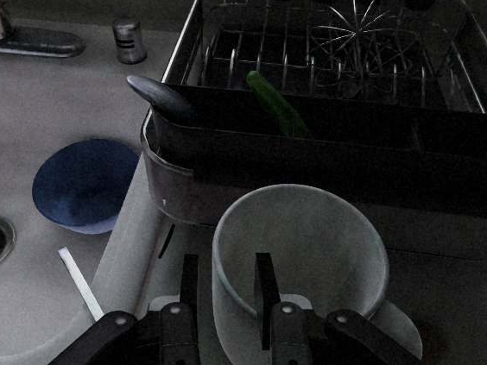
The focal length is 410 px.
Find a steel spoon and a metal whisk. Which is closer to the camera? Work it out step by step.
Steel spoon: pixel (140, 84), depth: about 29.2 cm
Metal whisk: pixel (357, 82), depth: about 39.3 cm
Compare the depths: 29.2 < 39.3
Answer: steel spoon
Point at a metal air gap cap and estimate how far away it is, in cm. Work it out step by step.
Position in the image: (127, 47)
Edge pixels: (123, 16), (134, 64)
Size in pixels = sqrt((134 - 123)^2 + (64 - 16)^2) = 49 px
Real size: about 6.6 cm
Depth = focal length * real size / size in pixels = 410 * 6.6 / 49 = 55.2 cm
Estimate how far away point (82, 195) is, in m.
0.665
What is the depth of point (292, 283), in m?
0.327
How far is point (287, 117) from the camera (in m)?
0.296
